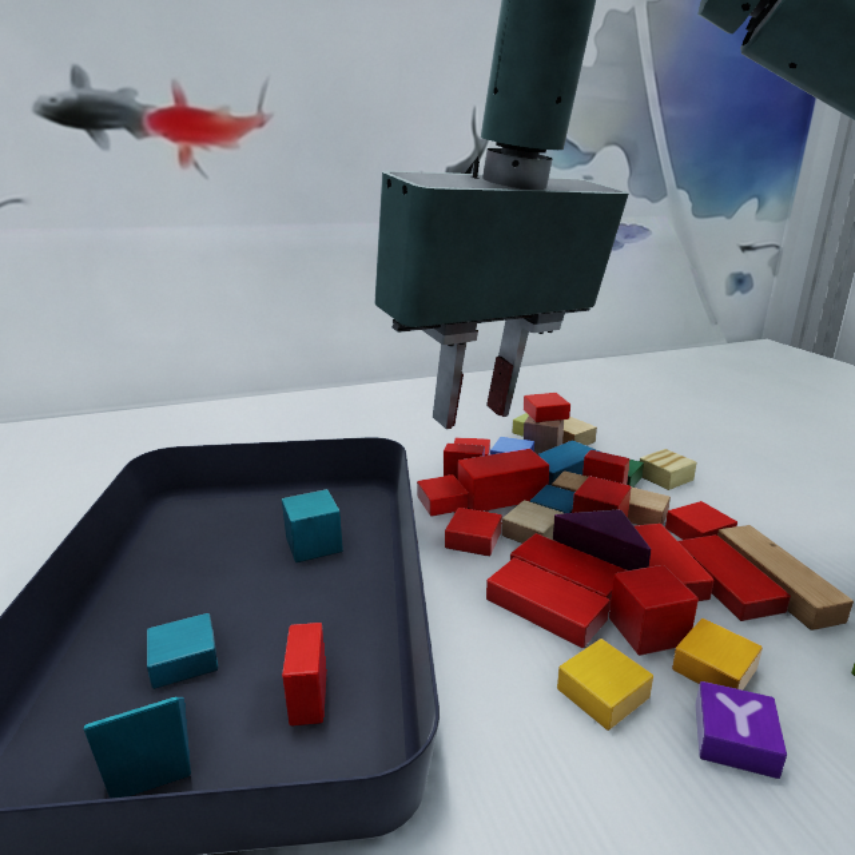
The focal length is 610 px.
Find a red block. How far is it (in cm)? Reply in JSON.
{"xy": [437, 501], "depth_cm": 41.6}
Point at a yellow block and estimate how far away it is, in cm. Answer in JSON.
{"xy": [612, 684], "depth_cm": 26.3}
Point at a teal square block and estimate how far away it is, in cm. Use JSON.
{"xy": [190, 660], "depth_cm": 28.1}
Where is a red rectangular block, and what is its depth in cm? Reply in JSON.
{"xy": [545, 596], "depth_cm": 31.8}
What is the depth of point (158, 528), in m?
0.407
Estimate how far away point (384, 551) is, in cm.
37.9
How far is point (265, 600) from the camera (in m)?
0.337
